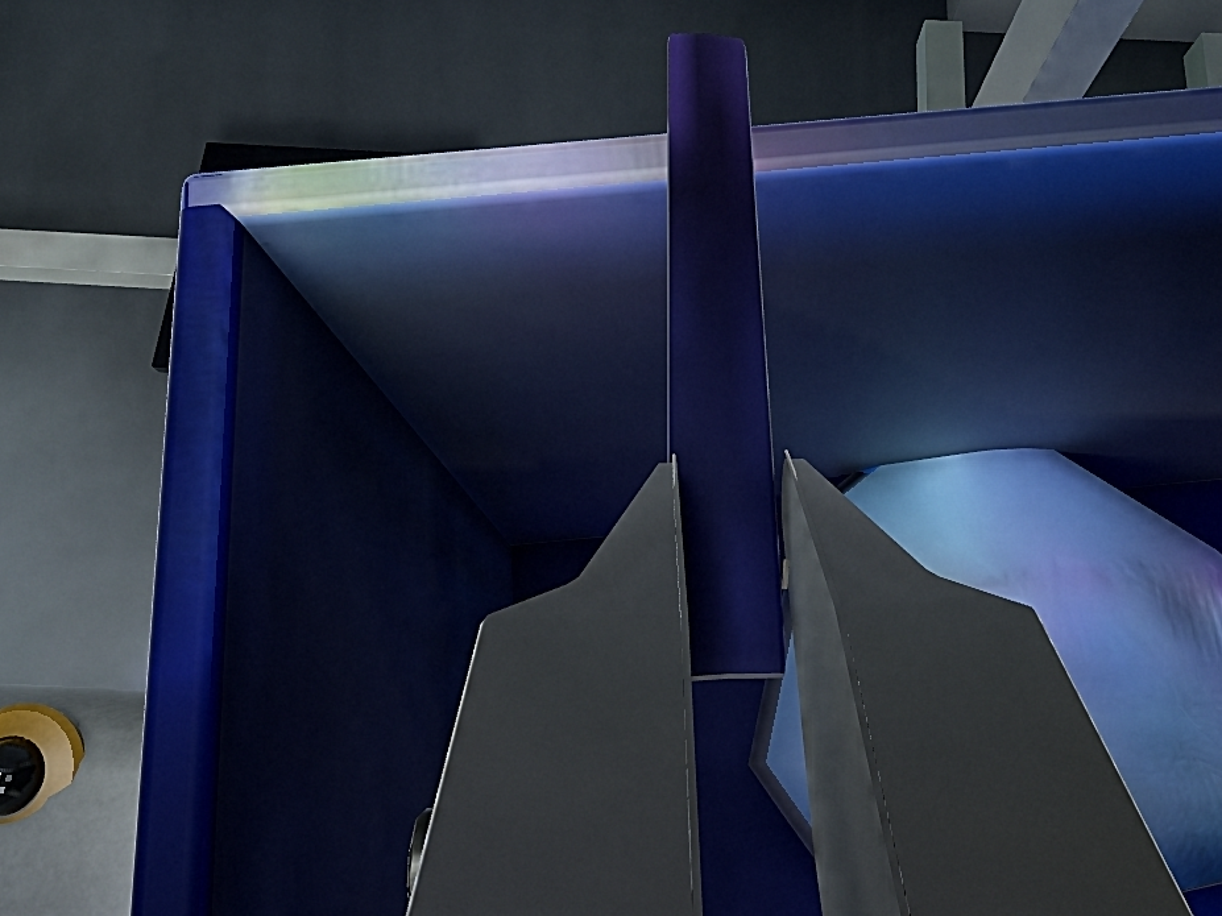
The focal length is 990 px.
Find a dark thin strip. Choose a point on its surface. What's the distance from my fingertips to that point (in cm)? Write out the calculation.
Where the fingertips would meet: at (721, 475), depth ≈ 9.7 cm
Dark thin strip: at (736, 595), depth ≈ 8.9 cm
Forward = object depth − fingertip depth = 8.9 − 9.7 = -0.8 cm
Right of the fingertips ≈ 0.1 cm
Down from the fingertips ≈ 1.0 cm
Distance = √(forward² + right² + down²) = √((-0.8)² + 0.1² + 1.0²) = 1.3 cm
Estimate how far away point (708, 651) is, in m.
0.087
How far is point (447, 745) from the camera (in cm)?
34.5
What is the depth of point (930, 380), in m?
0.338
